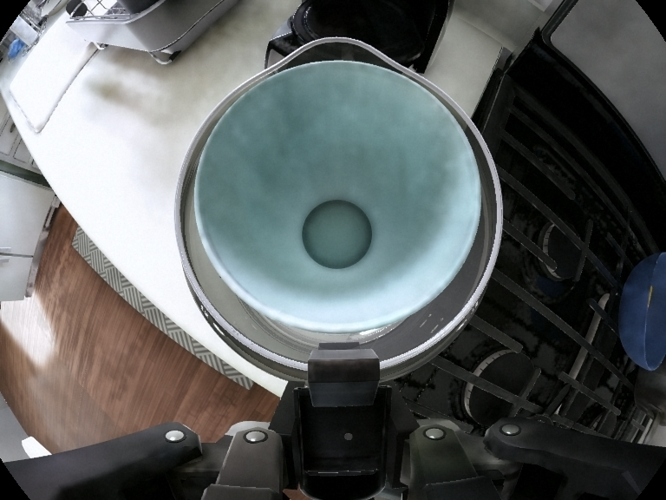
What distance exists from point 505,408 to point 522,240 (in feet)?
0.701

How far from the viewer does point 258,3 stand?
30.0cm

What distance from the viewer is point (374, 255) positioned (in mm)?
170

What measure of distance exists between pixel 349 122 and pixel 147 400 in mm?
1719

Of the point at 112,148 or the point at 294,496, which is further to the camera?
the point at 294,496

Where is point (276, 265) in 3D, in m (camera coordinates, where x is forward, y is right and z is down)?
(0.116, -0.025, 0.007)

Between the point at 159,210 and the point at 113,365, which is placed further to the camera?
the point at 113,365

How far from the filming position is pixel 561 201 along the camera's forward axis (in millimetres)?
303

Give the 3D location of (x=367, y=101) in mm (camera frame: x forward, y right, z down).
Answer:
(95, 13, -58)

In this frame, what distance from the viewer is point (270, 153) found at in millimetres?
111

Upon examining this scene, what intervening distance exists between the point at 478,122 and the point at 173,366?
152.4 centimetres

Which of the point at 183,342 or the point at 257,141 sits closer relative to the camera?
the point at 257,141

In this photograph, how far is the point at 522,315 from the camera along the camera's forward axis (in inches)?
11.45

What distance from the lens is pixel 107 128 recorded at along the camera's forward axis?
0.932ft

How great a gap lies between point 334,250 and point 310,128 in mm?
101

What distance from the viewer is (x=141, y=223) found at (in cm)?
27.2

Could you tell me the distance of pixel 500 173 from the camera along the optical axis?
241mm
